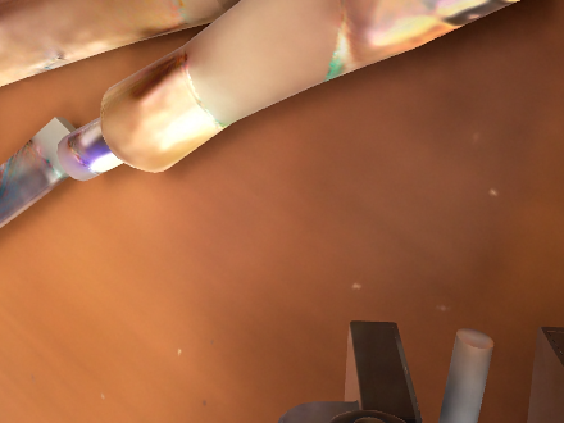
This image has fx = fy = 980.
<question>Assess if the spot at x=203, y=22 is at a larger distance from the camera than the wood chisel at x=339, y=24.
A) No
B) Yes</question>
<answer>B</answer>
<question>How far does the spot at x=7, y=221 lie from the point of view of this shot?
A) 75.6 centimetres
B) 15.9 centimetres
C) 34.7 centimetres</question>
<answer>C</answer>
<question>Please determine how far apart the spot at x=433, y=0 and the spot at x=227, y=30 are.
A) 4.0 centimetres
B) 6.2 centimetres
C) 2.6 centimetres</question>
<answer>B</answer>
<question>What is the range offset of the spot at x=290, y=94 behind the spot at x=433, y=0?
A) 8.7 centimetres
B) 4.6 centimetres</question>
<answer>B</answer>
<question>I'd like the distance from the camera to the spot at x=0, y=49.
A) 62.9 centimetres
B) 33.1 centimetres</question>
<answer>B</answer>
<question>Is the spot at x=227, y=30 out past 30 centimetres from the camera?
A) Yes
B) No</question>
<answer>B</answer>
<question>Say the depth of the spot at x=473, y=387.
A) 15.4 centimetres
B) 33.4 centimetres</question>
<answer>A</answer>
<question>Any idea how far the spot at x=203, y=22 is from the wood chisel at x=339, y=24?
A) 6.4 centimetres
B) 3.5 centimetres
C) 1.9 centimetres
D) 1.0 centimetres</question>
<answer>A</answer>
